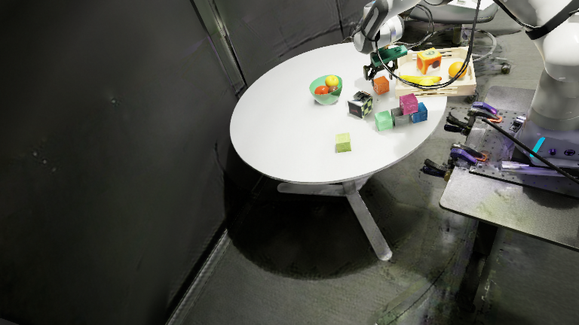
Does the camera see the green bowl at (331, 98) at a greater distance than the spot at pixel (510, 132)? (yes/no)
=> Yes.
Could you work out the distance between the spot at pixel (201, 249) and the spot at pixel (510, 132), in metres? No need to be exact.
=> 1.6 meters
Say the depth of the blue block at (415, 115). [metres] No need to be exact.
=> Close to 1.3 meters.
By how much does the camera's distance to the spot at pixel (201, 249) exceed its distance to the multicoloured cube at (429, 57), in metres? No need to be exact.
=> The spot at pixel (201, 249) sits 0.5 meters further back.
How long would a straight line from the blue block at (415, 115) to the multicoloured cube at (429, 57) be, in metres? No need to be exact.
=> Around 0.3 meters, point to point.
